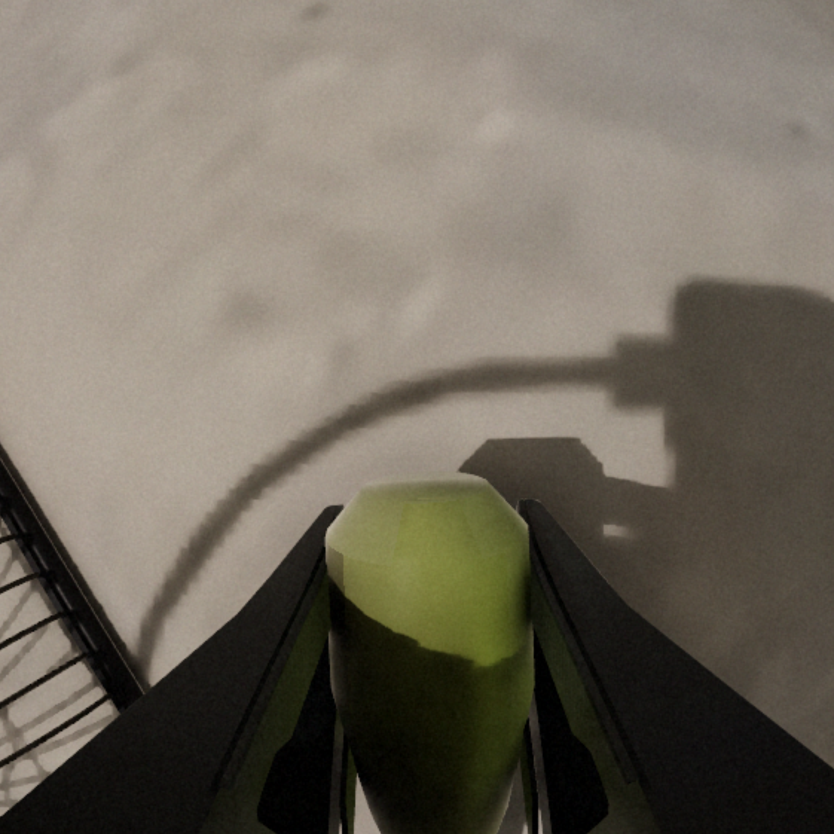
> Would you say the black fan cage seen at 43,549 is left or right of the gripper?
left
